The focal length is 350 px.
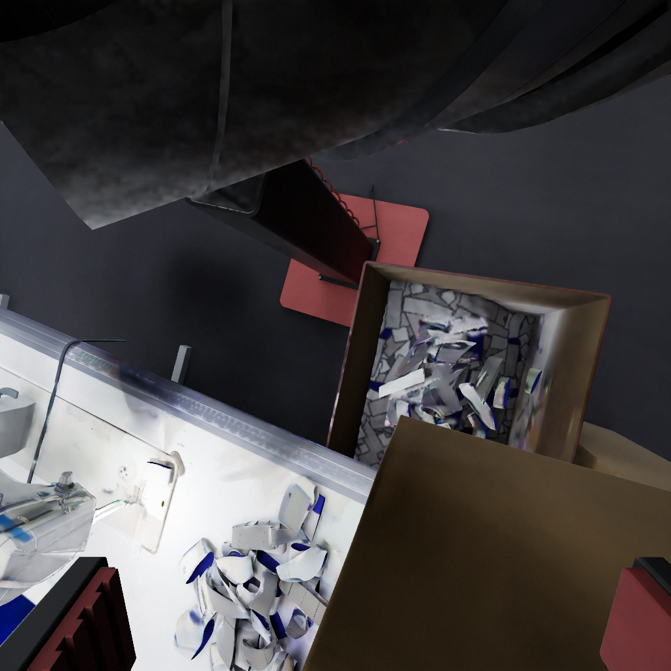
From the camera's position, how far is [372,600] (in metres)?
0.166

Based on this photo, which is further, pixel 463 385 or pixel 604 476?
pixel 463 385

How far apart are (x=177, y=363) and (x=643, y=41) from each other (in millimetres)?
1670

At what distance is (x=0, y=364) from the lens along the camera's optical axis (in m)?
0.823

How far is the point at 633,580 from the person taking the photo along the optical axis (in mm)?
58

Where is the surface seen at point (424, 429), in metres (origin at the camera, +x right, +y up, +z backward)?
(0.117, -0.124, -0.458)

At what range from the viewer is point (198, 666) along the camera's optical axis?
635mm

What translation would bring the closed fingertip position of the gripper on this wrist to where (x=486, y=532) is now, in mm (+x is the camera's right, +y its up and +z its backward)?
(103, -96, -175)

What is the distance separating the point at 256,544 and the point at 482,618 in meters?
0.484

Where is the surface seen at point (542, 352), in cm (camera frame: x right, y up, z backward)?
(53.8, -4.3, -90.5)

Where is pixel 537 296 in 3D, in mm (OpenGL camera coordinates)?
(410, 79, -707)

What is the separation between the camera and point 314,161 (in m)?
1.385

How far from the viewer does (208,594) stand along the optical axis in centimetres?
57.8

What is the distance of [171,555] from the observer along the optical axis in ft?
2.161

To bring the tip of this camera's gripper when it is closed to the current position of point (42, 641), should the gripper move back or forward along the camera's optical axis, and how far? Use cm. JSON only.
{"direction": "back", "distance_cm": 2.8}

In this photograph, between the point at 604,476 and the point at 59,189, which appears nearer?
the point at 59,189

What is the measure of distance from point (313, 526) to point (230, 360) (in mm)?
1035

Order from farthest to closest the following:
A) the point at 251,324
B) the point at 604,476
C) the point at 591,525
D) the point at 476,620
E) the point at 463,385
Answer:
the point at 251,324, the point at 463,385, the point at 604,476, the point at 591,525, the point at 476,620

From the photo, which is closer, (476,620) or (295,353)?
(476,620)

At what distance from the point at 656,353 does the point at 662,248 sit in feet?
1.018

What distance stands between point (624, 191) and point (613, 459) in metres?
0.886

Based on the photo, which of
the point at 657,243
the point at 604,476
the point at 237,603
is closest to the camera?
the point at 604,476

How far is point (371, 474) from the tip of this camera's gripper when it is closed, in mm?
520

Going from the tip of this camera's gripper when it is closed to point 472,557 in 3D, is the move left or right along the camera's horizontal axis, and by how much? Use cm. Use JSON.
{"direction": "right", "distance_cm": 7.9}

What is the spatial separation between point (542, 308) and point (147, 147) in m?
0.999

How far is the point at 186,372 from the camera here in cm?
156.0

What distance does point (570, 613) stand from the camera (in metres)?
0.194
